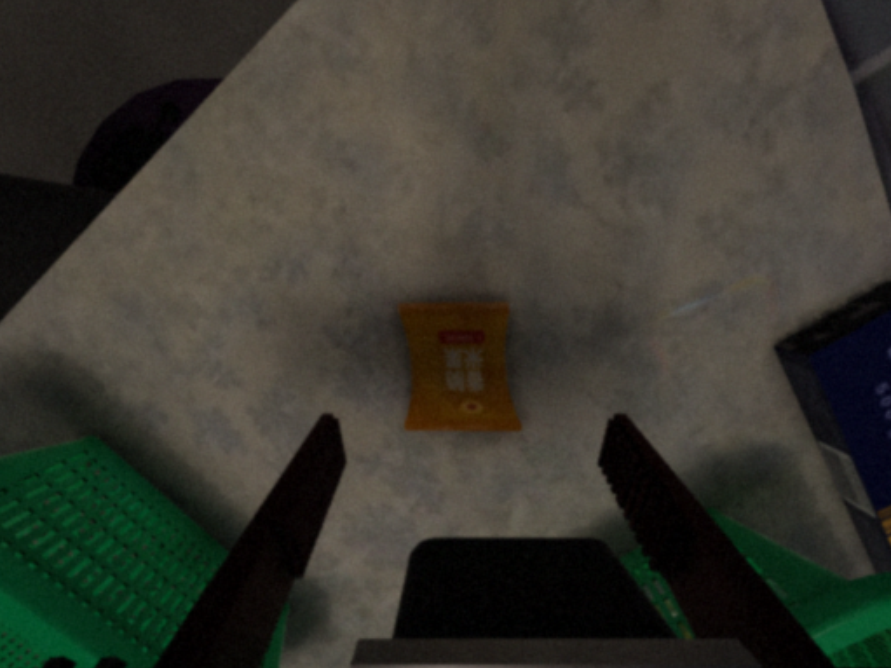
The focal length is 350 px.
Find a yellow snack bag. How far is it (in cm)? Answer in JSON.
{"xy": [454, 382], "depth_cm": 19.7}
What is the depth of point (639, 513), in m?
0.101
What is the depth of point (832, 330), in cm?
19.1
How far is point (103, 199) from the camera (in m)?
0.337
